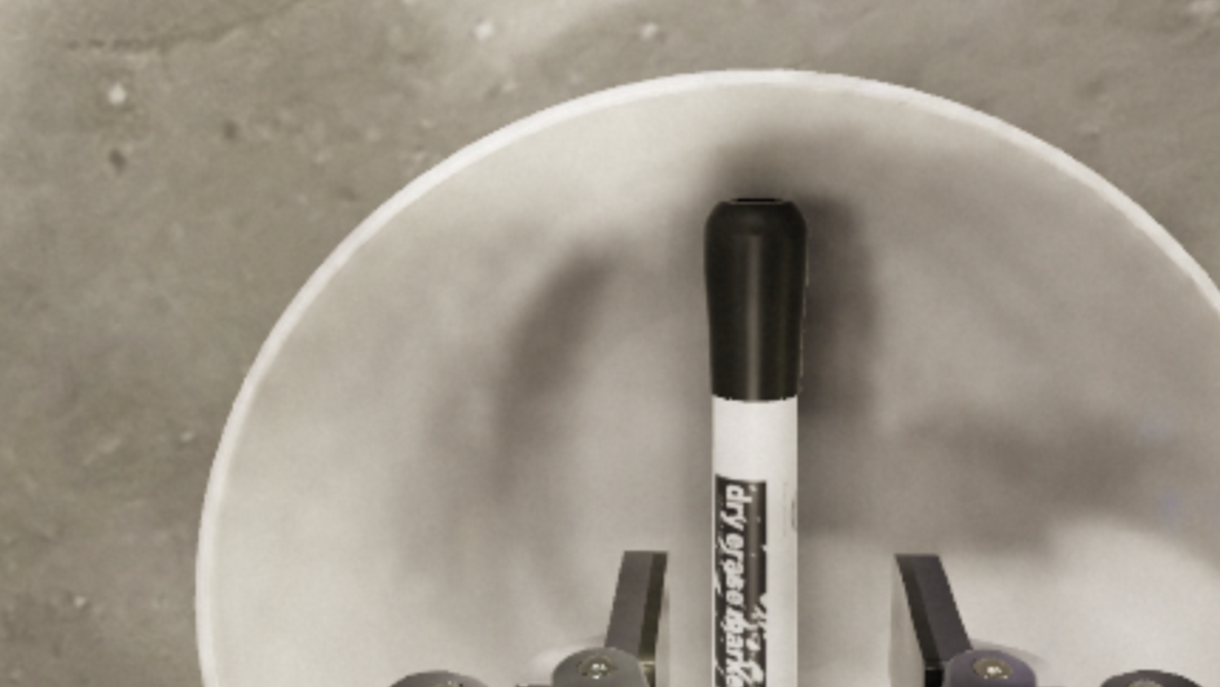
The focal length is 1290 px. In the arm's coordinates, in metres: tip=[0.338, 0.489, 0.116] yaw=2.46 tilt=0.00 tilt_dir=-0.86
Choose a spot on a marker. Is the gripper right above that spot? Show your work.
Marker: pixel (753, 557)
Going straight down, the gripper lands at: (775, 562)
Offset right in the picture ≈ -0.004 m
Offset up in the picture ≈ 0.002 m
Picture right, in the arm's axes = (cos(yaw), sin(yaw)) = (cos(2.46), sin(2.46)) = (-0.777, 0.630)
Picture up, in the arm's axes = (-sin(yaw), cos(yaw)) = (-0.630, -0.777)
Move = offset right * picture right + offset up * picture up = -0.004 * (-0.777, 0.630) + 0.002 * (-0.630, -0.777) = (0.002, -0.004) m
Target = tip + move = (0.338, 0.489) + (0.002, -0.004) = (0.340, 0.485) m
Length of the move = sqrt(0.002^2 + (-0.004)^2) = 0.004 m
Lined up (within 0.02 m)? 0.004 < 0.02, so yes
